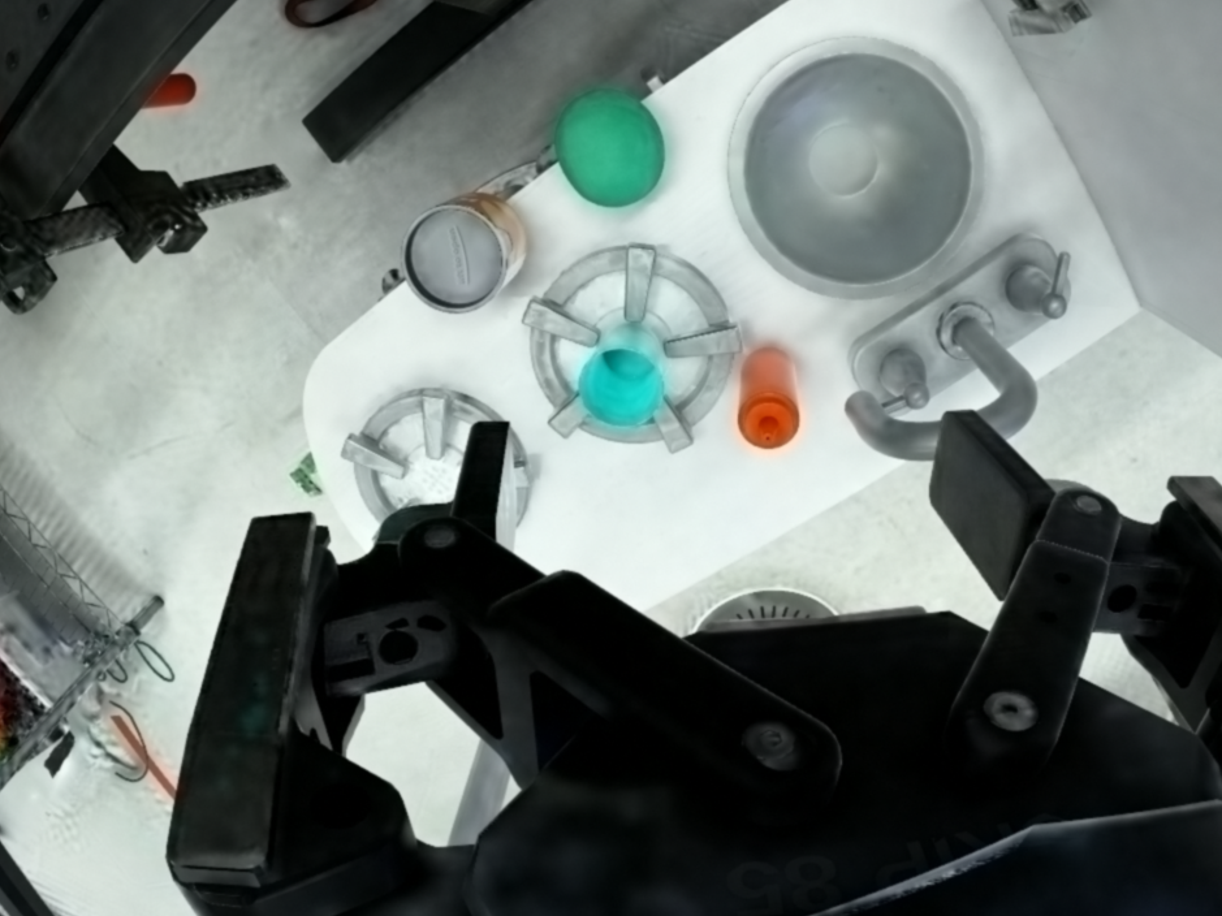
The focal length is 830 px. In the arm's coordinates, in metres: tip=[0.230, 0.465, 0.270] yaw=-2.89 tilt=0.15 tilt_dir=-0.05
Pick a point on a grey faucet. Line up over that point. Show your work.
Grey faucet: at (1010, 419)
Where the gripper would land: (707, 199)
Error right in the image: about 0.149 m
Error up in the image: about -0.074 m
Image right, in the arm's axes = (cos(yaw), sin(yaw)) = (cos(-2.89), sin(-2.89)) = (-0.969, -0.249)
Image up, in the arm's axes = (-sin(yaw), cos(yaw)) = (0.249, -0.969)
Move = error right * image right + error up * image up = 0.149 * (-0.969, -0.249) + (-0.074) * (0.249, -0.969) = (-0.163, 0.035) m
Target = tip + move = (0.230, 0.465) + (-0.163, 0.035) = (0.067, 0.500) m
Length of the move = sqrt((-0.163)^2 + 0.035^2) = 0.167 m
Lined up before moving (within 0.02 m)? 0.167 >= 0.02, so no
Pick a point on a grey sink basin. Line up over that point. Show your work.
Grey sink basin: at (855, 116)
Where the gripper would land: (707, 199)
Error right in the image: about 0.101 m
Error up in the image: about 0.055 m
Image right, in the arm's axes = (cos(yaw), sin(yaw)) = (cos(-2.89), sin(-2.89)) = (-0.969, -0.249)
Image up, in the arm's axes = (-sin(yaw), cos(yaw)) = (0.249, -0.969)
Move = error right * image right + error up * image up = 0.101 * (-0.969, -0.249) + 0.055 * (0.249, -0.969) = (-0.084, -0.078) m
Target = tip + move = (0.230, 0.465) + (-0.084, -0.078) = (0.146, 0.387) m
Length of the move = sqrt((-0.084)^2 + (-0.078)^2) = 0.115 m
Lined up before moving (within 0.02 m)? 0.115 >= 0.02, so no
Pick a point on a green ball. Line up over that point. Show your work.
Green ball: at (596, 128)
Where the gripper would land: (707, 199)
Error right in the image: about -0.061 m
Error up in the image: about 0.047 m
Image right, in the arm's axes = (cos(yaw), sin(yaw)) = (cos(-2.89), sin(-2.89)) = (-0.969, -0.249)
Image up, in the arm's axes = (-sin(yaw), cos(yaw)) = (0.249, -0.969)
Move = error right * image right + error up * image up = -0.061 * (-0.969, -0.249) + 0.047 * (0.249, -0.969) = (0.071, -0.030) m
Target = tip + move = (0.230, 0.465) + (0.071, -0.030) = (0.301, 0.435) m
Length of the move = sqrt(0.071^2 + (-0.030)^2) = 0.077 m
Lined up before moving (within 0.02 m)? 0.077 >= 0.02, so no
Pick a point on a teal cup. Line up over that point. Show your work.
Teal cup: at (613, 393)
Where the gripper would land: (707, 199)
Error right in the image: about -0.053 m
Error up in the image: about -0.114 m
Image right, in the arm's axes = (cos(yaw), sin(yaw)) = (cos(-2.89), sin(-2.89)) = (-0.969, -0.249)
Image up, in the arm's axes = (-sin(yaw), cos(yaw)) = (0.249, -0.969)
Move = error right * image right + error up * image up = -0.053 * (-0.969, -0.249) + (-0.114) * (0.249, -0.969) = (0.023, 0.124) m
Target = tip + move = (0.230, 0.465) + (0.023, 0.124) = (0.253, 0.589) m
Length of the move = sqrt(0.023^2 + 0.124^2) = 0.126 m
Lined up before moving (within 0.02 m)? 0.126 >= 0.02, so no
